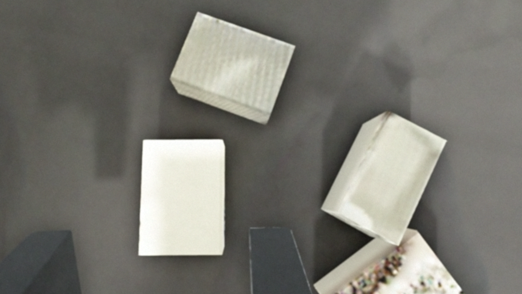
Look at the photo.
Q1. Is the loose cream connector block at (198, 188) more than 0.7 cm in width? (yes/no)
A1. Yes.

